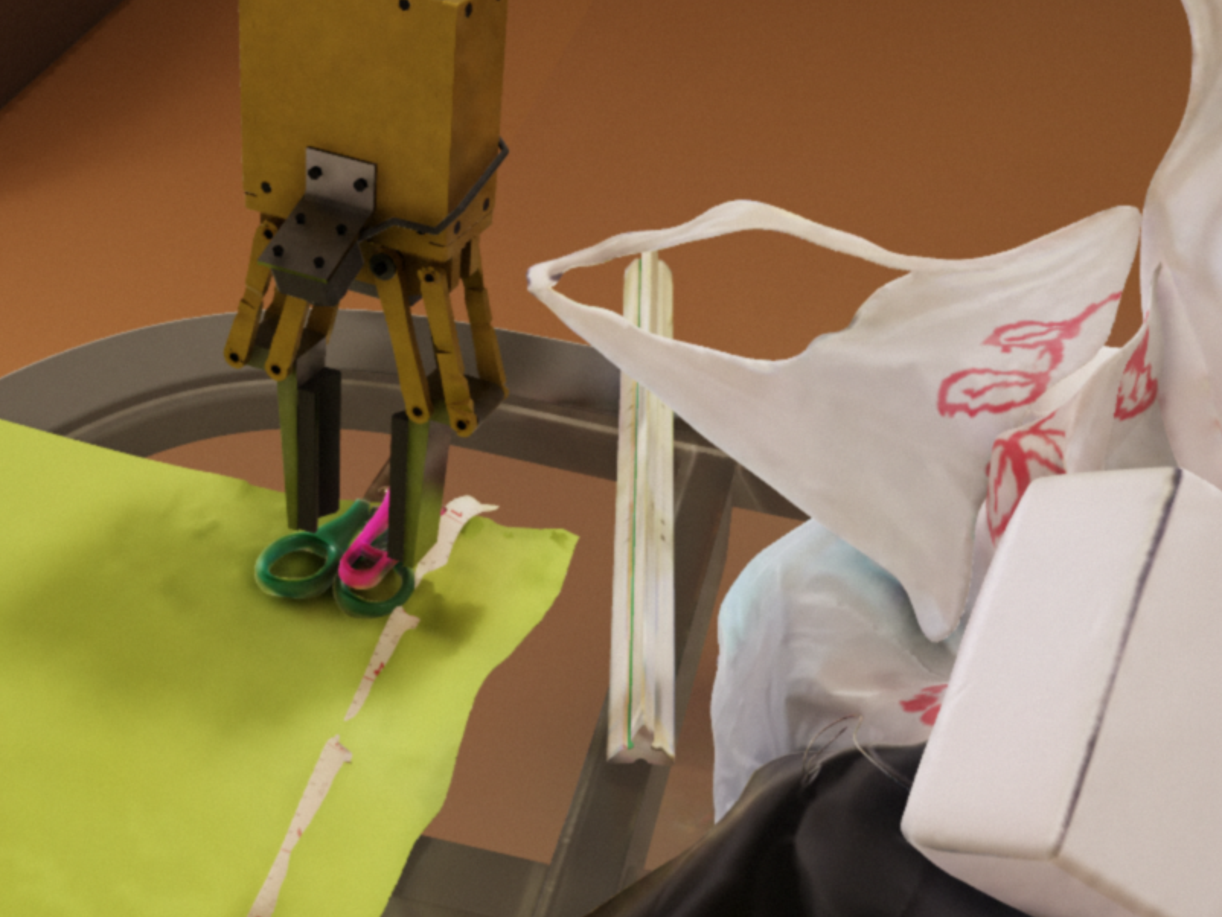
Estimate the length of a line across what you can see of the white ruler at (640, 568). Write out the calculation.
True span ~ 2.5 cm
Edges: (614, 568), (673, 568)
Span in the image = 673 - 614 = 59 px
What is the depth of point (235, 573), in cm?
68.3
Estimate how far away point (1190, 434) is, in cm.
57.4
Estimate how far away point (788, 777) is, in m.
0.50
